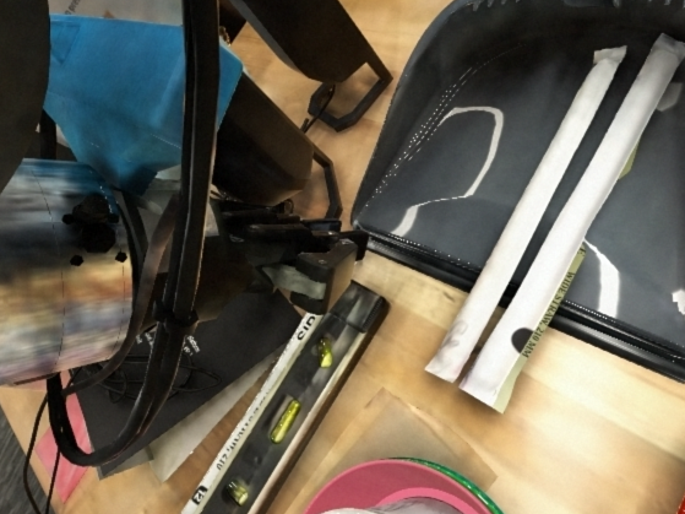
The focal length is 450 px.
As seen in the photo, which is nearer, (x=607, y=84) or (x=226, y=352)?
(x=607, y=84)

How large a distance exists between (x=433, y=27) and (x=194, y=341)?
0.956 feet

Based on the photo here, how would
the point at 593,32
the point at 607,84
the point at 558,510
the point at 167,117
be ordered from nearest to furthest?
1. the point at 167,117
2. the point at 558,510
3. the point at 607,84
4. the point at 593,32

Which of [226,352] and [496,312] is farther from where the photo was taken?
[226,352]

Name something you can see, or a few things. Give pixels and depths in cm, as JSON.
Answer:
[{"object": "black spirit level", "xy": [261, 456], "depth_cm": 30.4}, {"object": "black speaker", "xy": [282, 17], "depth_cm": 32.2}, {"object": "white paper wrapped straw", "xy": [500, 369], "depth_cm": 24.6}]

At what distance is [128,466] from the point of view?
33.4 centimetres

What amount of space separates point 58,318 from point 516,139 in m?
0.291

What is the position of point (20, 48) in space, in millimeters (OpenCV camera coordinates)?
(-50, -32, 72)

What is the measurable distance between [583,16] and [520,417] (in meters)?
0.277

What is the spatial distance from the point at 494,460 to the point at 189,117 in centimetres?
24.1

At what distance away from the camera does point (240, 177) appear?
1.002 feet

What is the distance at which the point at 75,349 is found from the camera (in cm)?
17.2

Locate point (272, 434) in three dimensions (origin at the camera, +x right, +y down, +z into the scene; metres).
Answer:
(-0.047, 0.121, 0.305)

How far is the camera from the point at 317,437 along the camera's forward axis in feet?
1.004

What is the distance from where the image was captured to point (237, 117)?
27.4 centimetres

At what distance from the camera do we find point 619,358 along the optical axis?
241 millimetres

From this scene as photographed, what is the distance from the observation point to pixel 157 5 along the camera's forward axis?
39.0cm

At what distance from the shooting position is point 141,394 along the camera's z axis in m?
0.142
